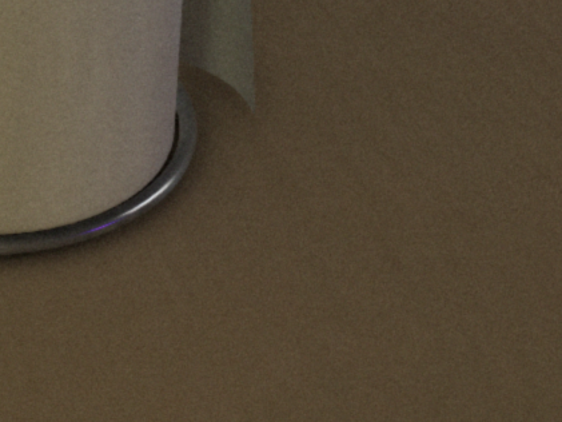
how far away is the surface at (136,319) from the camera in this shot 613 mm
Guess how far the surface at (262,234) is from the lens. 656 mm
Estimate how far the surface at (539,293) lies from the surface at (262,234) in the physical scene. 94 mm
